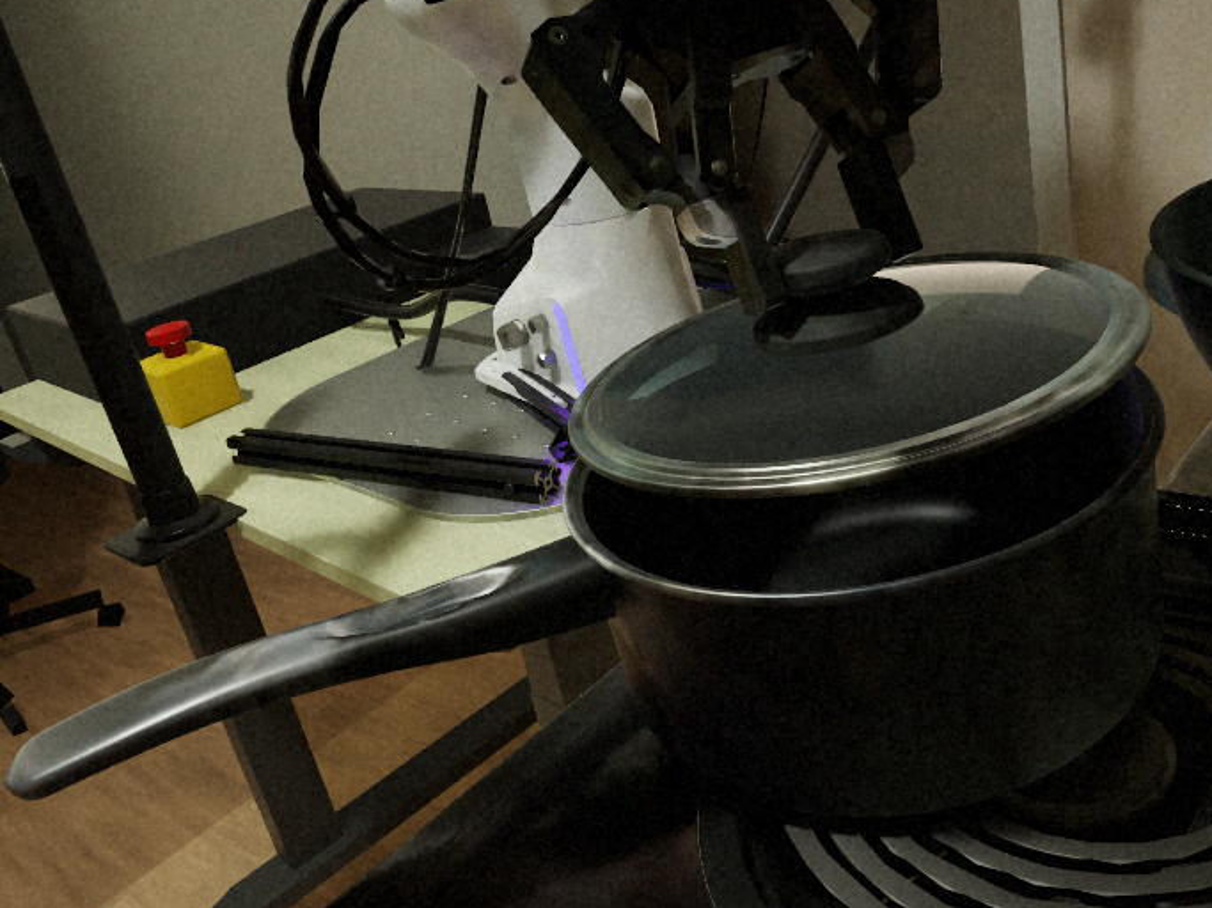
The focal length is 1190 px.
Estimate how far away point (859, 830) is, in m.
0.405
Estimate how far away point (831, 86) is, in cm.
37.3
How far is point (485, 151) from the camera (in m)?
2.006
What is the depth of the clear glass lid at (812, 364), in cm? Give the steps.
Actual span ~ 18.7 cm
Edge pixels: (573, 404), (1149, 308)
Span in the image = sqrt((1149 - 573)**2 + (404 - 308)**2) = 584 px
Depth = focal length * actual span / span in the image = 1190 * 18.7 / 584 = 38.1 cm
